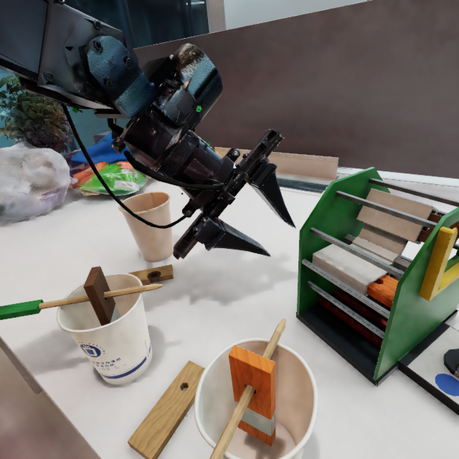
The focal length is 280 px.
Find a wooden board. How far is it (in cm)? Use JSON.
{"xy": [166, 416], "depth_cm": 23.5}
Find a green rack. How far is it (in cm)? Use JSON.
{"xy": [421, 346], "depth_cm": 26.5}
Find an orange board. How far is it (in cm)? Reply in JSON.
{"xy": [254, 366], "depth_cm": 15.4}
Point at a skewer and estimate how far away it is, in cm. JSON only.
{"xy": [31, 306], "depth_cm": 24.3}
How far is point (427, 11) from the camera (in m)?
0.488
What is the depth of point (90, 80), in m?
0.212
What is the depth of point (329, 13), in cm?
57.0
